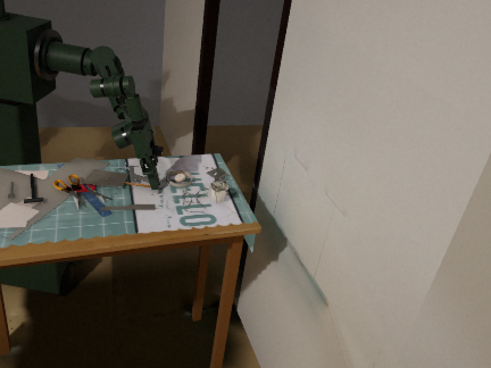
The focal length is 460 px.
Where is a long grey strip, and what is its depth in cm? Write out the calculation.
Pixel: (144, 207)
Opposite edges: (101, 208), (155, 206)
Size in pixels = √((155 - 101)² + (208 - 206)²) = 54 px
Physical size ≈ 15.9 cm
Depth = focal length · physical size / size in pixels = 460 · 15.9 / 54 = 135.4 cm
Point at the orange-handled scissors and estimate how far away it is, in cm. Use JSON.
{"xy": [65, 186], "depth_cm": 142.3}
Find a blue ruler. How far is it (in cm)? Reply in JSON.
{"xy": [97, 206], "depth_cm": 138.1}
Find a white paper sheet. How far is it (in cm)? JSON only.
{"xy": [22, 214], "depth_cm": 129.3}
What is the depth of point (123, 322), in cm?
200.4
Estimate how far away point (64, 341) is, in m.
1.876
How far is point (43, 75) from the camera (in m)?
1.706
